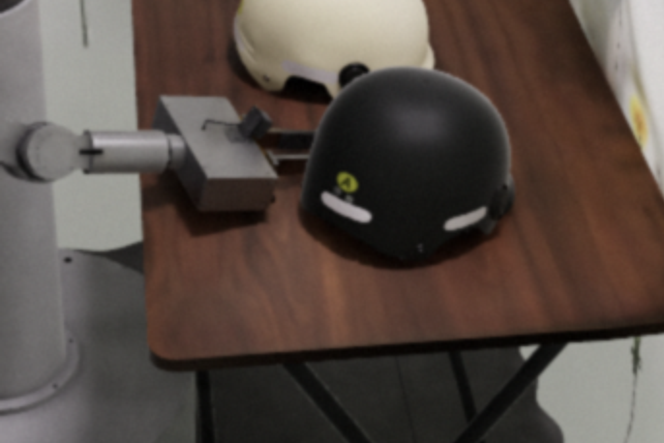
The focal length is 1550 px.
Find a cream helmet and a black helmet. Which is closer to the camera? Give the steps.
Cream helmet: pixel (351, 14), depth ≈ 187.2 cm
Black helmet: pixel (415, 178), depth ≈ 163.5 cm
Depths: 163.5 < 187.2
Answer: black helmet
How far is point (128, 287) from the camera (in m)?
2.29
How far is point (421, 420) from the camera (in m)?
2.51
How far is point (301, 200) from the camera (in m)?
1.73
